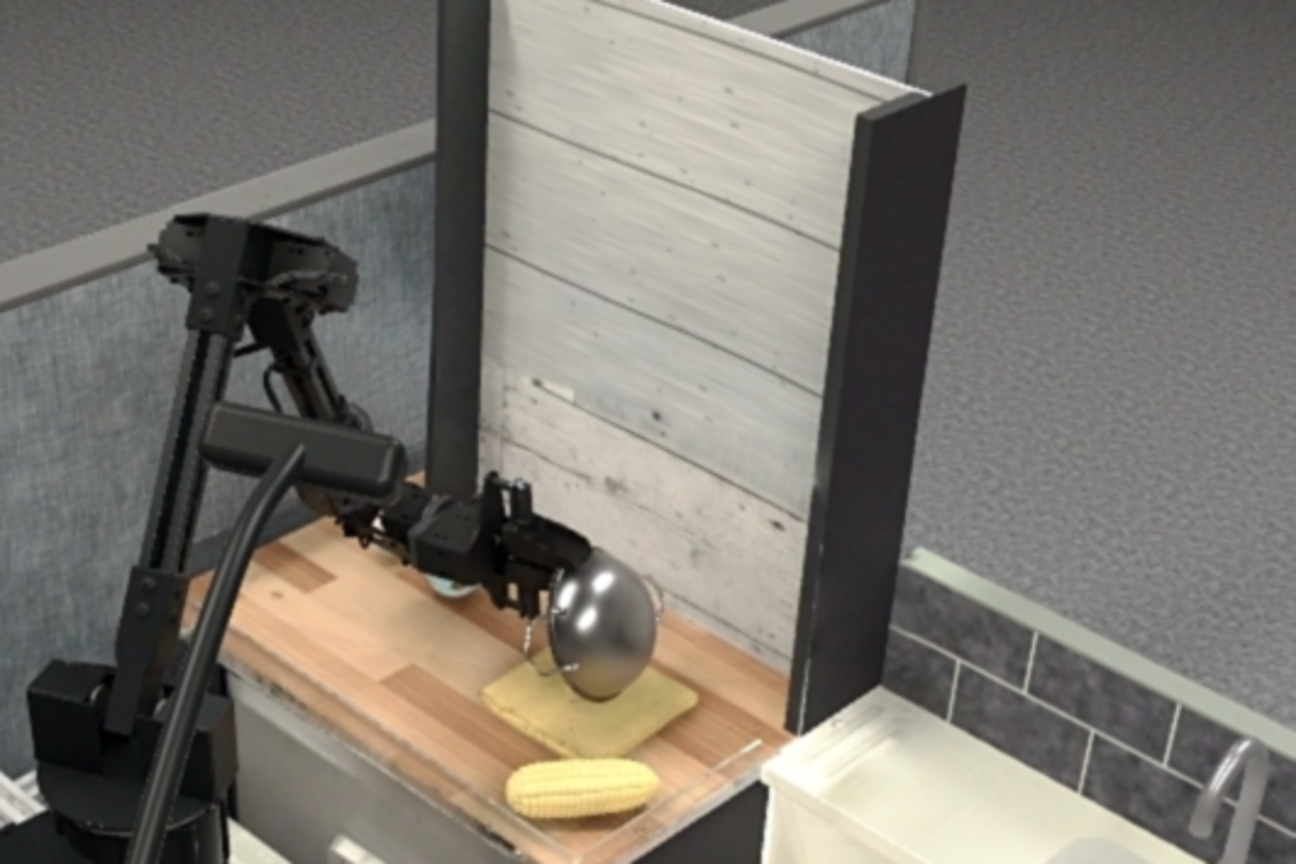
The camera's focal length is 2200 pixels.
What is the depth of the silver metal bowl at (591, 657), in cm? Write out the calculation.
True span ≈ 8.4 cm
Edges: (566, 684), (628, 566)
Span in the image = √((628 − 566)² + (684 − 566)²) = 133 px
Depth = focal length × true span / span in the image = 2200 × 8.4 / 133 = 138.9 cm
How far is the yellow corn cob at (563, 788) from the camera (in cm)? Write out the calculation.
True span ≈ 9.2 cm
Edges: (505, 788), (658, 788)
Span in the image = 658 − 505 = 153 px
Depth = focal length × true span / span in the image = 2200 × 9.2 / 153 = 132.3 cm
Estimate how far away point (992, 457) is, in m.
2.89
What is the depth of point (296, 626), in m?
1.47
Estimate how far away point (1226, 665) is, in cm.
251.0
